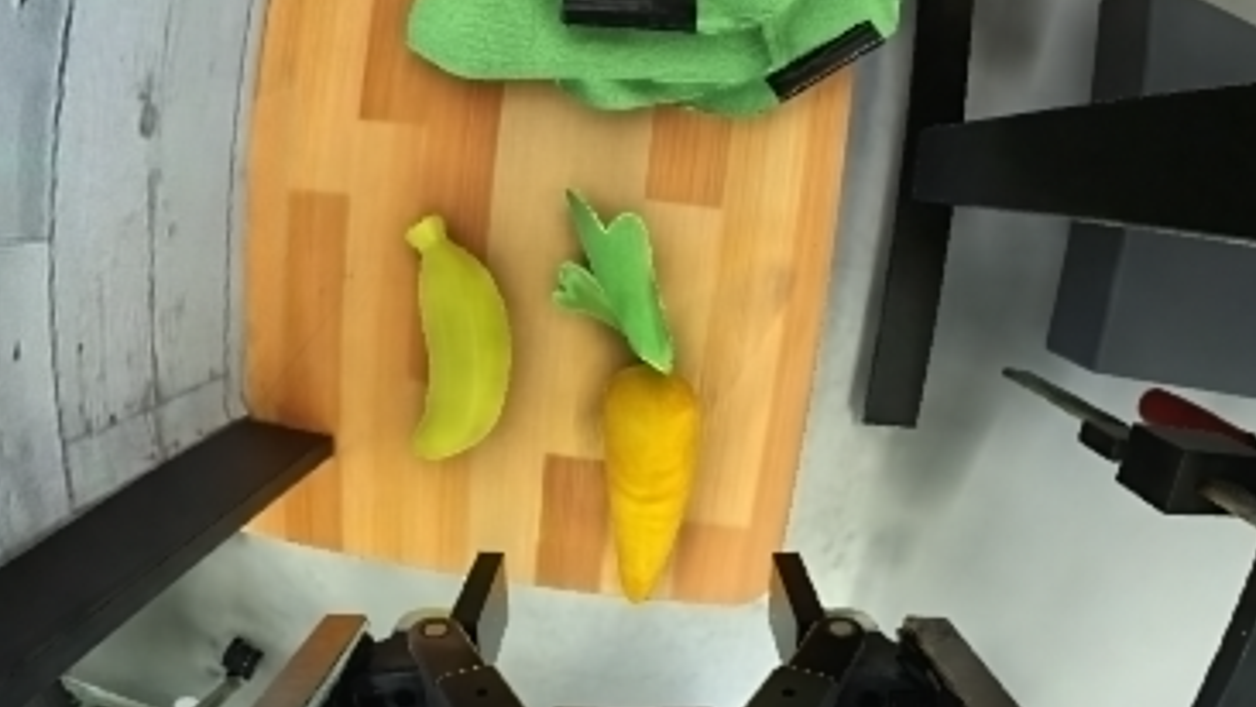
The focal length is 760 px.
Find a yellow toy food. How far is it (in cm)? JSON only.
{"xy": [458, 413], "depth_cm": 27.4}
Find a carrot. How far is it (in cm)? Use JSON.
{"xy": [640, 427], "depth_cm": 26.6}
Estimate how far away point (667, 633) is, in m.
0.941
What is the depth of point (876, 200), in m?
0.862
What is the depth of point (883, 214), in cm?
86.4
